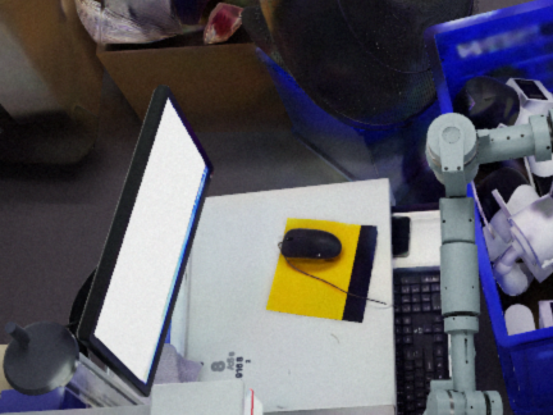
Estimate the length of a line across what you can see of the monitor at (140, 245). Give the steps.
Actual size ~ 44.4 cm
Endpoints: (106, 365), (180, 107)
Apparent size = sqrt((180 - 106)**2 + (365 - 107)**2) = 268 px
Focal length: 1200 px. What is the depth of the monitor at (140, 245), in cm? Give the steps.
Distance = focal length * actual size / apparent size = 1200 * 44.4 / 268 = 198.8 cm
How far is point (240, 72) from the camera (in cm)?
306.5
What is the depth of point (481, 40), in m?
2.606
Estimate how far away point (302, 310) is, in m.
2.236
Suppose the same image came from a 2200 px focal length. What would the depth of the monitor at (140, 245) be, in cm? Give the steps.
Distance = focal length * actual size / apparent size = 2200 * 44.4 / 268 = 364.5 cm
